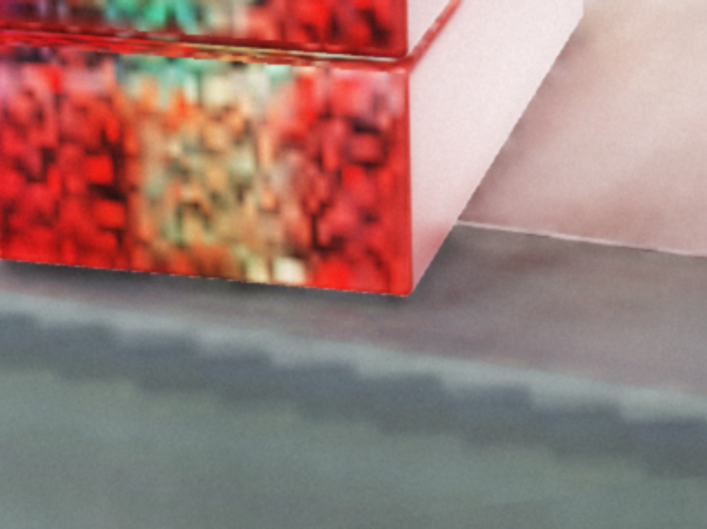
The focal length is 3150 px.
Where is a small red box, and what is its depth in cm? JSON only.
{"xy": [336, 171], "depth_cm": 41.4}
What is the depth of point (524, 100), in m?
0.477
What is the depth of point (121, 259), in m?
0.429
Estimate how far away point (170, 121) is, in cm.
41.8
